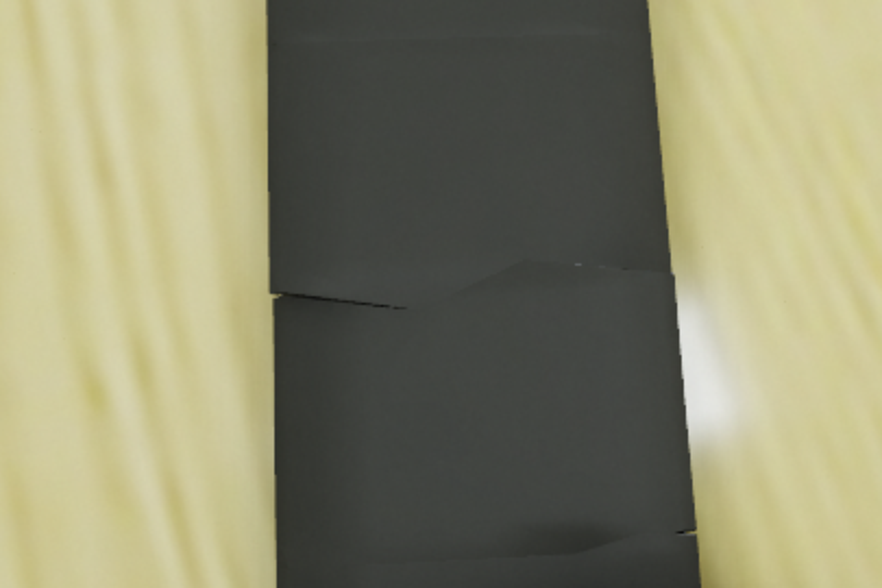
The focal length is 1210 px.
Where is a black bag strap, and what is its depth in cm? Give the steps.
Position in the image: (410, 190)
Endpoints: (272, 302), (676, 294)
Span in pixels = √((676 - 272)² + (302 - 294)²) = 404 px
Physical span ≈ 3.7 cm
Distance = focal length · physical span / span in pixels = 1210 · 3.7 / 404 = 11.1 cm
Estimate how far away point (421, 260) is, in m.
0.112
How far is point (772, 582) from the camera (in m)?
0.117
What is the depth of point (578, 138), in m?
0.116
